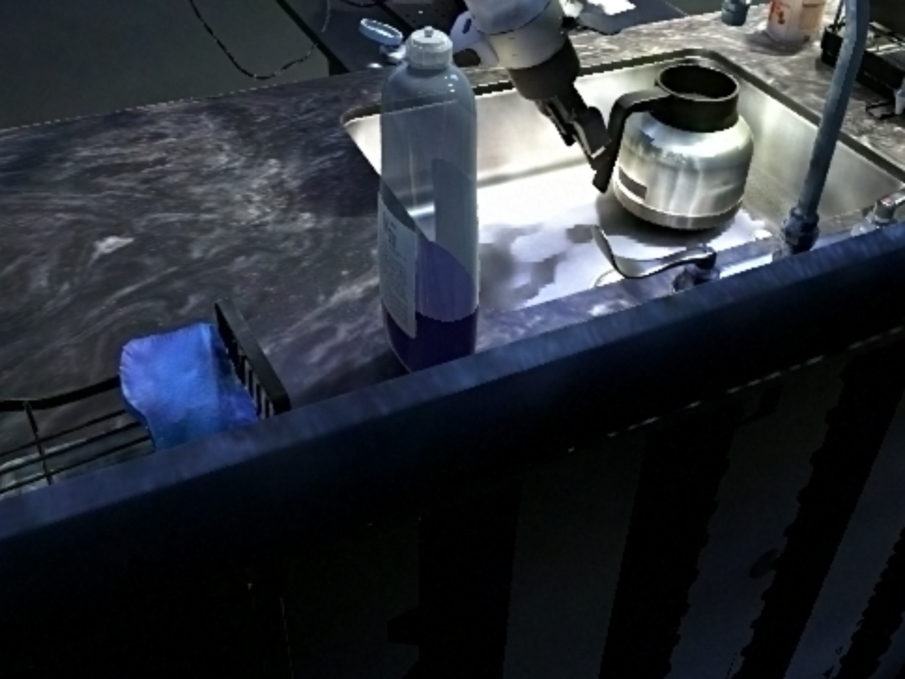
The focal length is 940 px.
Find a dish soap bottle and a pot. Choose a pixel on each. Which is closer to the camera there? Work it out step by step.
Dish soap bottle: pixel (442, 137), depth ~ 58.6 cm
Pot: pixel (672, 139), depth ~ 110.0 cm
Depths: 58.6 < 110.0
Answer: dish soap bottle
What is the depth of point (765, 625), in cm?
102.7
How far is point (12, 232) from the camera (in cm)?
83.2
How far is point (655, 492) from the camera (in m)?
0.75
